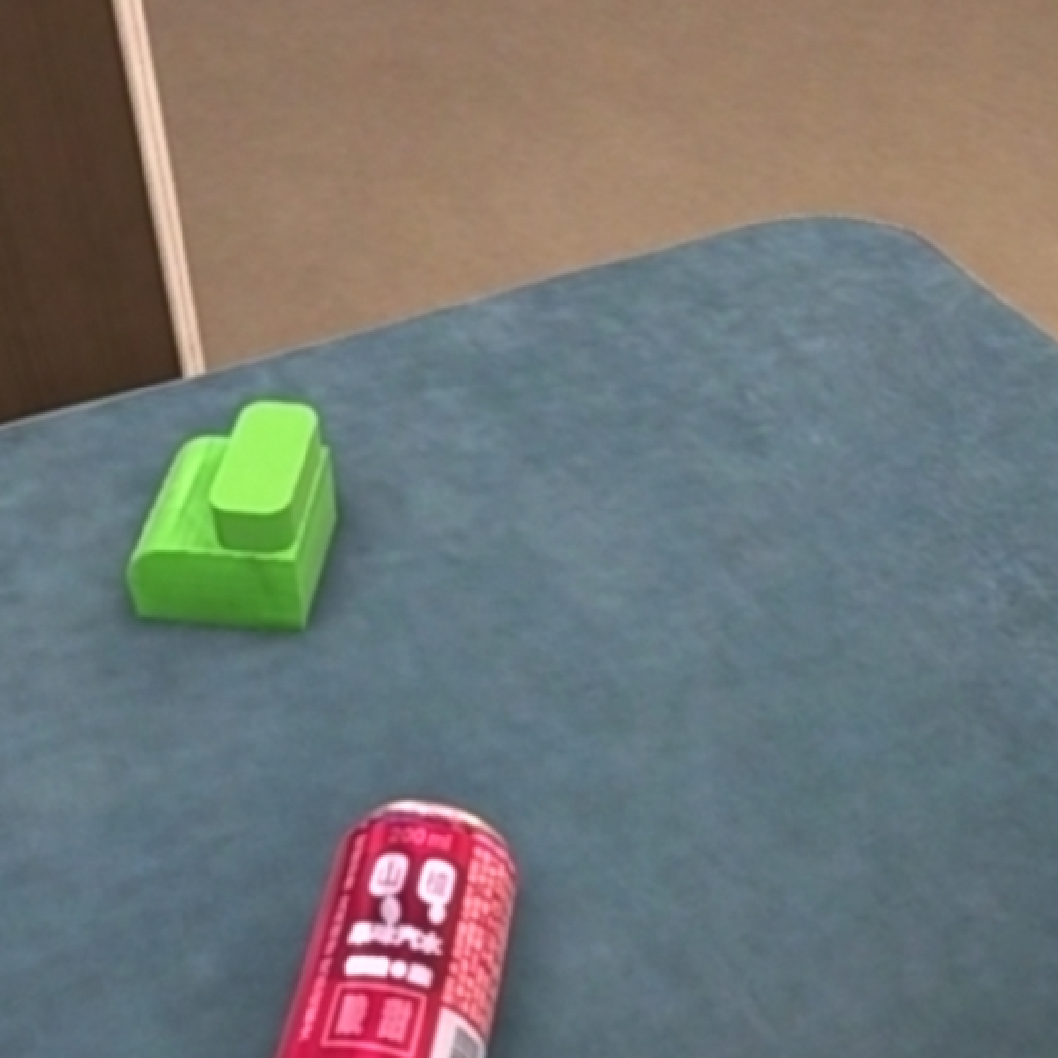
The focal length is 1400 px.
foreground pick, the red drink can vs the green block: The red drink can.
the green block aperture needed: 7.0 cm.
